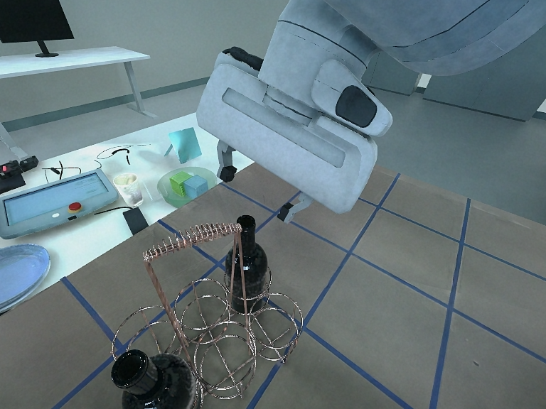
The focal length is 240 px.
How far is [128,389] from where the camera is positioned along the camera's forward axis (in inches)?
7.88

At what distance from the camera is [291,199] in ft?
2.57

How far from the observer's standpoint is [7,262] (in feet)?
2.11

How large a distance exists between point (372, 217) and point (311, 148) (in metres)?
0.59

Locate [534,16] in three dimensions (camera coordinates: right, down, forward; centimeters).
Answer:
(12.4, -8.9, 11.4)

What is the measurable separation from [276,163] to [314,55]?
9.9cm

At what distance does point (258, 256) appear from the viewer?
382 mm

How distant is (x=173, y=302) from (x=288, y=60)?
50.4 cm

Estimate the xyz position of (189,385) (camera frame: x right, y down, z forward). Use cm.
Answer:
(-9.5, 20.7, 27.4)

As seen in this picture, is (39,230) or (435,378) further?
(39,230)

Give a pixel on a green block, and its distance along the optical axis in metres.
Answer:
(176, 181), 0.848 metres

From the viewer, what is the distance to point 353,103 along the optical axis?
0.614 feet

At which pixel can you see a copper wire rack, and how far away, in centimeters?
(162, 297), 25.0 centimeters

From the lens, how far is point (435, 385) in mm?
420

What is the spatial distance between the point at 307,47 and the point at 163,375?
13.20 inches

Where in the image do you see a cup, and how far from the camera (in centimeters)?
(126, 186), 76.9 centimeters

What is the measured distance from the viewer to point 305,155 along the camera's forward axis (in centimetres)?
22.9

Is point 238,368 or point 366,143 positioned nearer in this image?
point 366,143

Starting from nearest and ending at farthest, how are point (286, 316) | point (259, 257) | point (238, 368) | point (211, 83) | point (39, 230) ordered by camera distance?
point (211, 83) < point (259, 257) < point (238, 368) < point (286, 316) < point (39, 230)

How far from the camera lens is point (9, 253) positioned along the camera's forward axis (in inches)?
25.78
